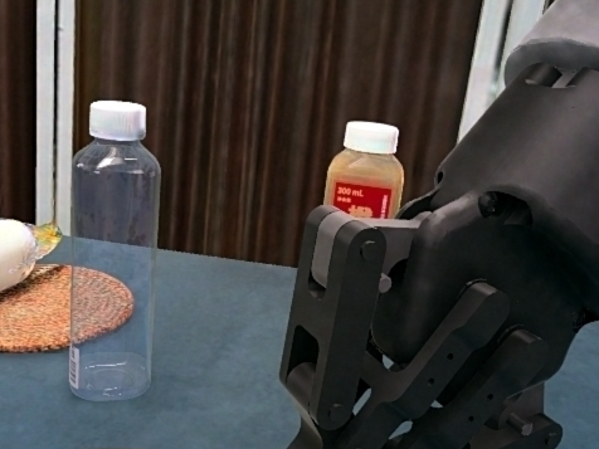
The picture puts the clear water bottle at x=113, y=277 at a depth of 39.7 cm.
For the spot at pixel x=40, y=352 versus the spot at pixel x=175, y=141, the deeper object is the spot at pixel x=175, y=141.
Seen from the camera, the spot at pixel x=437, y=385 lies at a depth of 20.4 cm.
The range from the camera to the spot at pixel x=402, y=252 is 20.0 cm.
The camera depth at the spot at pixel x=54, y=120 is 82.3 cm.
